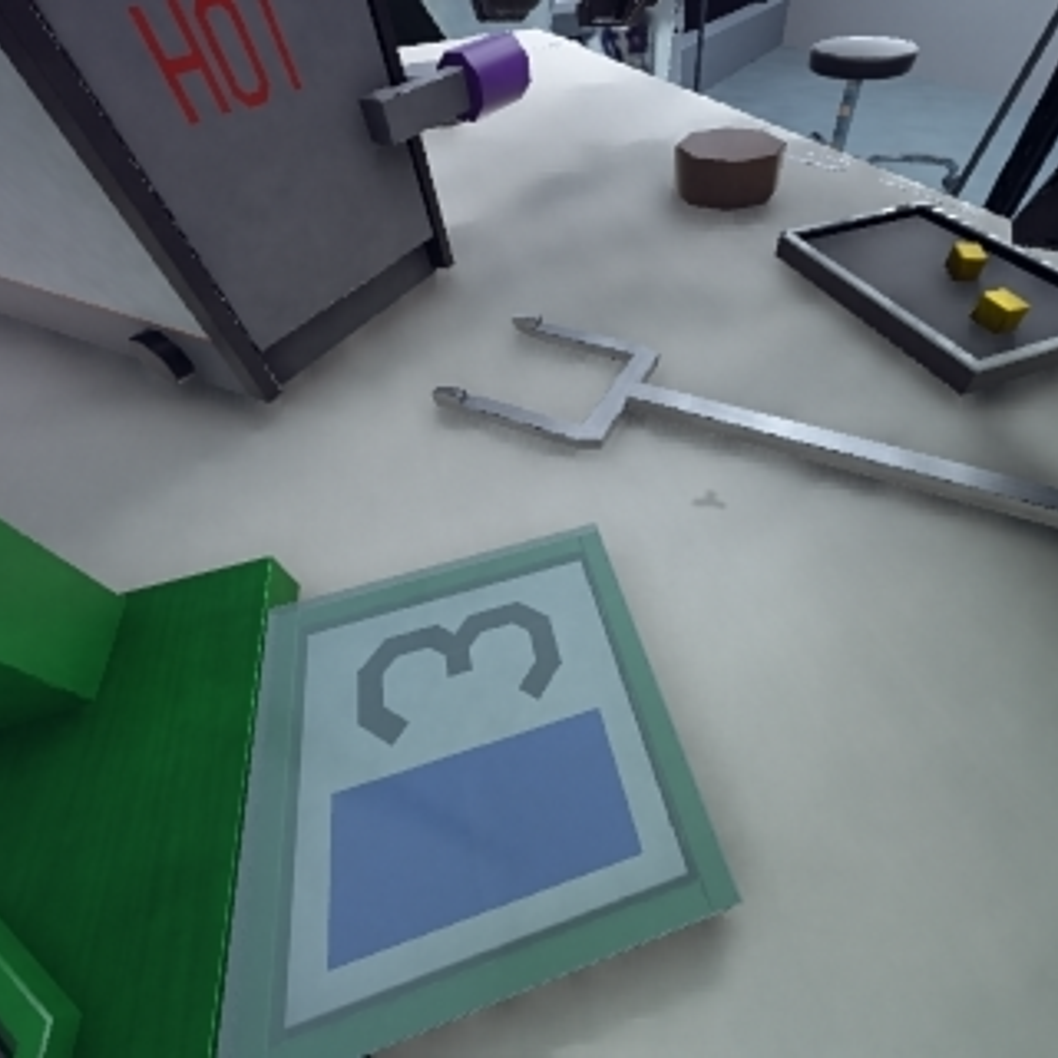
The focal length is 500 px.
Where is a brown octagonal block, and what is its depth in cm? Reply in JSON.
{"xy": [735, 180], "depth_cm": 20.7}
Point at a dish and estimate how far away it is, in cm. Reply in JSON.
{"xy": [904, 285], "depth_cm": 16.4}
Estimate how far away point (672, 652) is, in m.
0.095
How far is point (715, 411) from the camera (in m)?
0.129
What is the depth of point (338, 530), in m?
0.117
